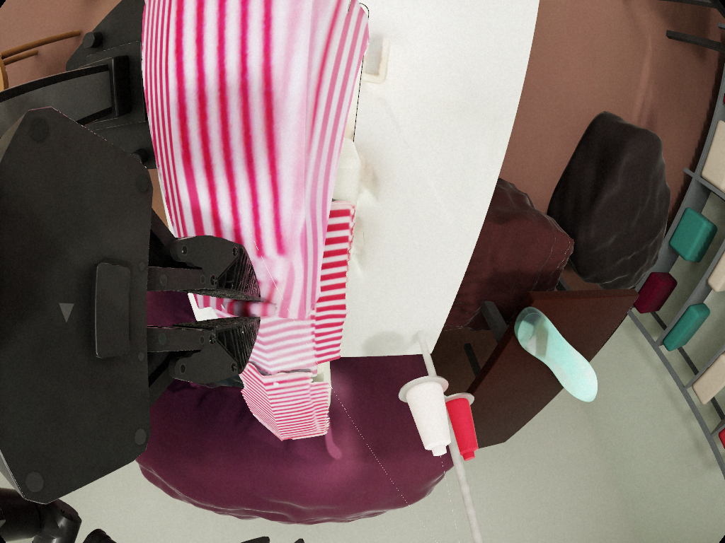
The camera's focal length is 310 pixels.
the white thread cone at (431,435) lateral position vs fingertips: 6.1 inches right
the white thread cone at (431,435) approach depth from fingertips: 11.1 inches
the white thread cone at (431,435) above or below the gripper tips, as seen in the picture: below
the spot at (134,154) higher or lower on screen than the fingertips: higher
